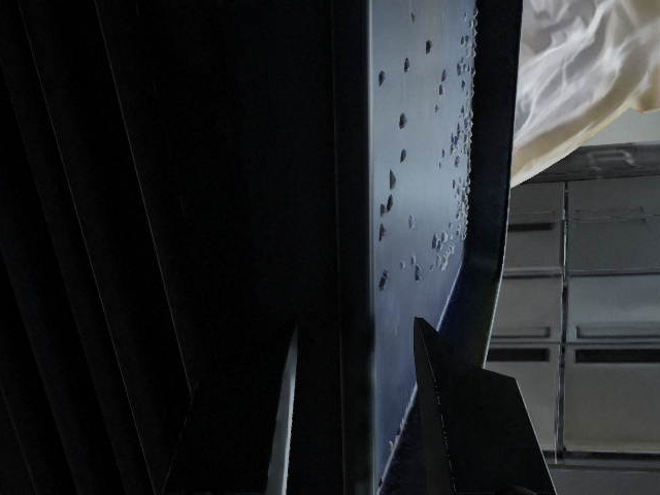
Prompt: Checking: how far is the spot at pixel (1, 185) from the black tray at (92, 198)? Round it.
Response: ~2 cm

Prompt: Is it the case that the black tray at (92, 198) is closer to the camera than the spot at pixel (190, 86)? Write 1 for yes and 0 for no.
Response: 1

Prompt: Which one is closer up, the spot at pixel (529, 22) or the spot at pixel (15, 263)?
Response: the spot at pixel (15, 263)

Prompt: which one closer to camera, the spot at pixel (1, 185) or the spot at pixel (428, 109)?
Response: the spot at pixel (1, 185)

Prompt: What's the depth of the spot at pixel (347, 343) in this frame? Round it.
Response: ~15 cm

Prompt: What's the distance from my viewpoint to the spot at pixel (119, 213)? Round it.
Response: ~16 cm

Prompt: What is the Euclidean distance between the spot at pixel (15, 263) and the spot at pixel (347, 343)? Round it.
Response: ~7 cm

